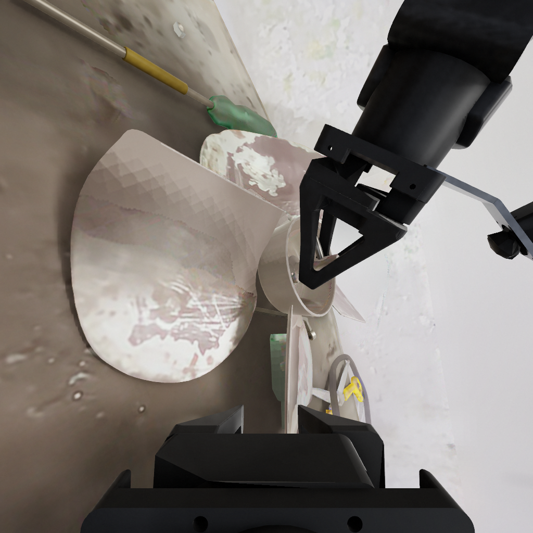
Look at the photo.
1. What direction, left or right, puts the gripper in line with the dark cable?
[A] left [B] right
[B]
2. For alignment with the yellow handled shears at (356, 384), would you move the gripper left or right?
[A] right [B] left
[A]
3. In the wrist camera image, what side-to-side and up-down translation aligns the tool tip with the green screwdriver at (242, 115)?
[A] left: 27mm / down: 260mm [B] right: 27mm / up: 260mm [C] right: 27mm / down: 260mm [D] left: 27mm / up: 260mm
[D]
4. Which is nearer to the fingertips of the gripper, point (183, 15) or point (303, 393)?
[A] point (183, 15) [B] point (303, 393)
[B]
